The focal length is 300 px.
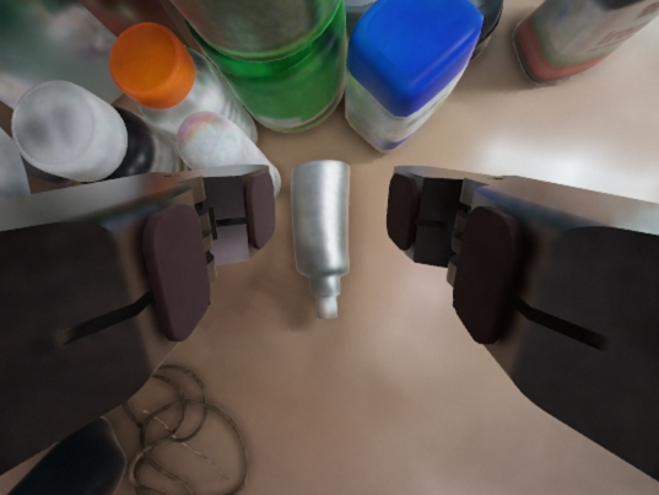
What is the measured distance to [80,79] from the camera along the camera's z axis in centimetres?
24.0

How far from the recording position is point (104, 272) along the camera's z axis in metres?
0.05

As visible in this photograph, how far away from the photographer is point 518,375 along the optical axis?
5.8 cm

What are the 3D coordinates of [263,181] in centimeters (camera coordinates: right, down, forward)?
(-2.8, -2.7, 12.3)

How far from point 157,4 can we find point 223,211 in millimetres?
183

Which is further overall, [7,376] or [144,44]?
[144,44]

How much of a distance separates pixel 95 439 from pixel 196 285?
10.55 inches

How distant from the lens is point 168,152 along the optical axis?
0.667 feet

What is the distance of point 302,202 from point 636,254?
0.19 metres

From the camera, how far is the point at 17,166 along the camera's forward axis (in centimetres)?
18.0

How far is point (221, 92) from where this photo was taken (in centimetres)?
18.9

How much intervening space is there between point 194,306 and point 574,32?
0.884 feet

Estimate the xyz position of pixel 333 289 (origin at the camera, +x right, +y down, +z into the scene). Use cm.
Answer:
(0.3, 3.2, 21.9)

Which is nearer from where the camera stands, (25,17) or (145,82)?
(145,82)

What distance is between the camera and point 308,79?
0.625 feet

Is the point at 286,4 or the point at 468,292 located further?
the point at 286,4

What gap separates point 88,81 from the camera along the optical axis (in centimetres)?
24.5
